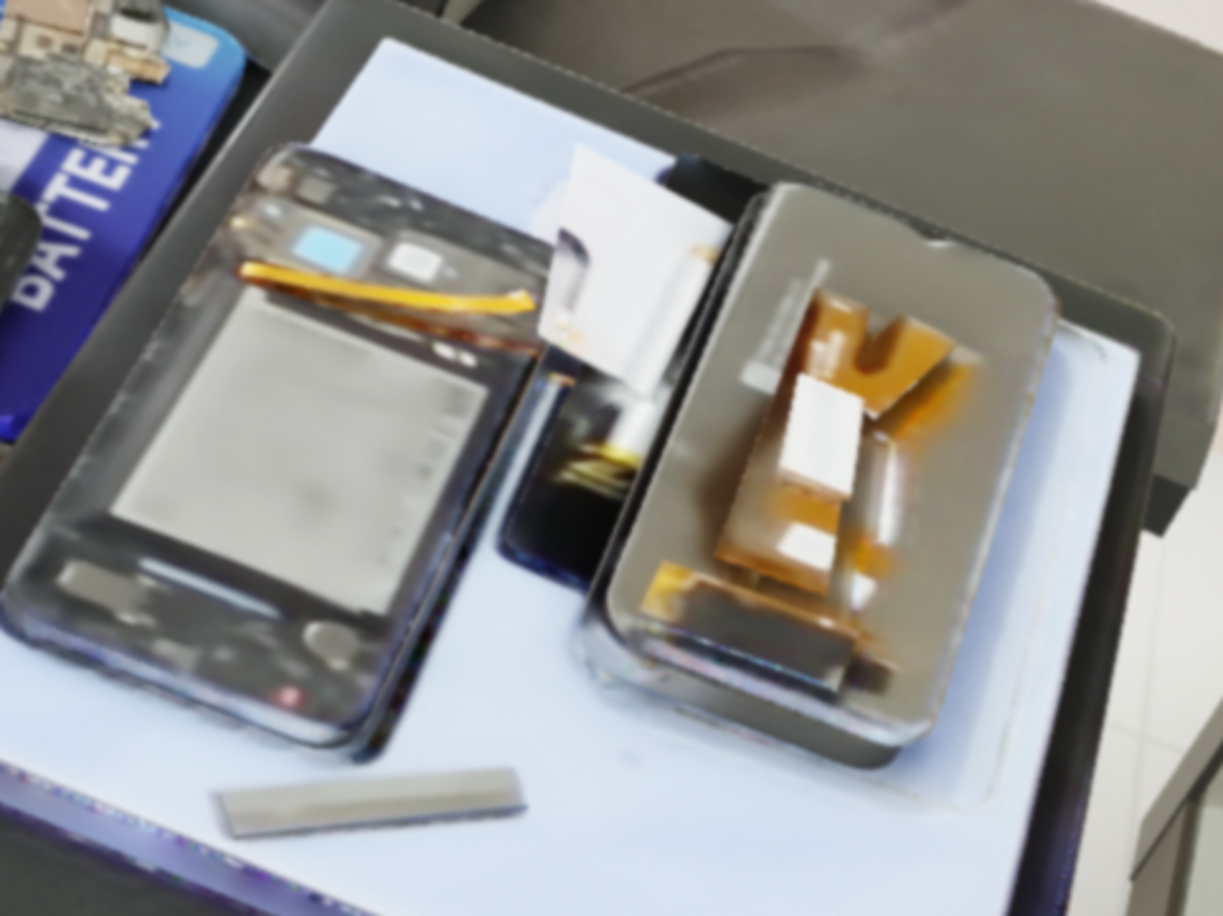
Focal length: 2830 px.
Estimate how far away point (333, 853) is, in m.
0.510
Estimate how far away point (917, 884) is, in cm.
54.9
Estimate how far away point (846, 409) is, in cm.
60.8
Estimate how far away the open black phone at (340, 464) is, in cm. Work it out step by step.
Actual size: about 7.5 cm
Edge pixels: (134, 365), (464, 523)
Size in pixels = sqrt((464 - 134)^2 + (523 - 365)^2) = 366 px
Depth = focal length * actual size / size in pixels = 2830 * 7.5 / 366 = 58.0 cm
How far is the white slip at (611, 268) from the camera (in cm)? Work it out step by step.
Actual size: about 3.6 cm
Edge pixels: (555, 242), (694, 308)
Size in pixels = sqrt((694 - 555)^2 + (308 - 242)^2) = 154 px
Depth = focal length * actual size / size in pixels = 2830 * 3.6 / 154 = 66.2 cm
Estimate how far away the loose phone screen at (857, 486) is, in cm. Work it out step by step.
Actual size: about 7.6 cm
Edge pixels: (664, 408), (992, 542)
Size in pixels = sqrt((992 - 664)^2 + (542 - 408)^2) = 354 px
Depth = focal length * actual size / size in pixels = 2830 * 7.6 / 354 = 60.8 cm
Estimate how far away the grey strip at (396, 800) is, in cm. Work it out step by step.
Actual size: about 5.7 cm
Edge pixels: (226, 816), (522, 789)
Size in pixels = sqrt((522 - 226)^2 + (816 - 789)^2) = 297 px
Depth = focal length * actual size / size in pixels = 2830 * 5.7 / 297 = 54.3 cm
